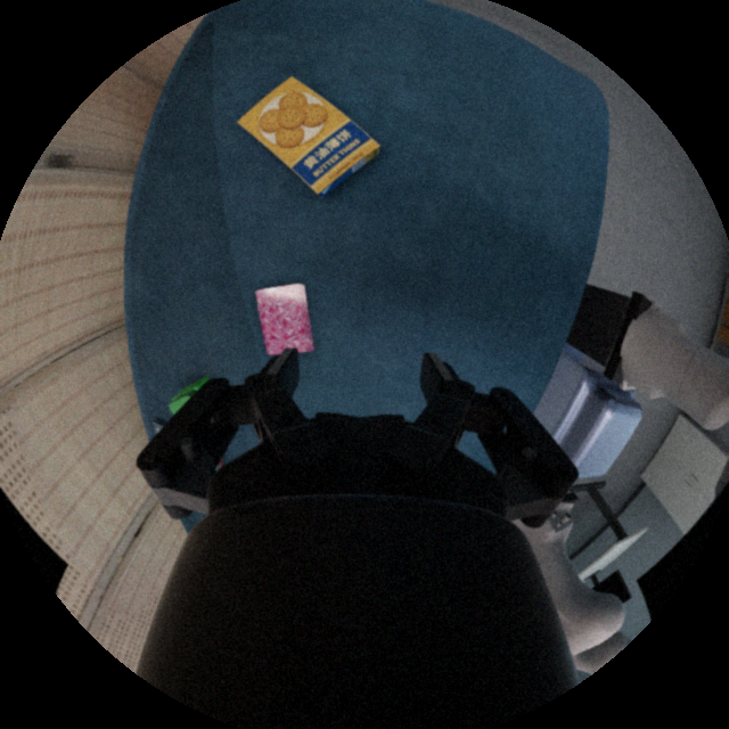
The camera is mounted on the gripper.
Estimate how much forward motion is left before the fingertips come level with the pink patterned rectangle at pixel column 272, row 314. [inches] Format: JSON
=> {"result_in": 6.6}
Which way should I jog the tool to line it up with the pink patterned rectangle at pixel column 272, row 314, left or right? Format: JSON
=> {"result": "left"}
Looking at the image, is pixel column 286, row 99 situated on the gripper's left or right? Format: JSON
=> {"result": "left"}
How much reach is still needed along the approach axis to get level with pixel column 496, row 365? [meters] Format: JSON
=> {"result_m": 0.173}
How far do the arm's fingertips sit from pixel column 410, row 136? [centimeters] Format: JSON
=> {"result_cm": 28.2}
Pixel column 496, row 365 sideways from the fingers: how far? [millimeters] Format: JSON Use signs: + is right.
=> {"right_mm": 191}
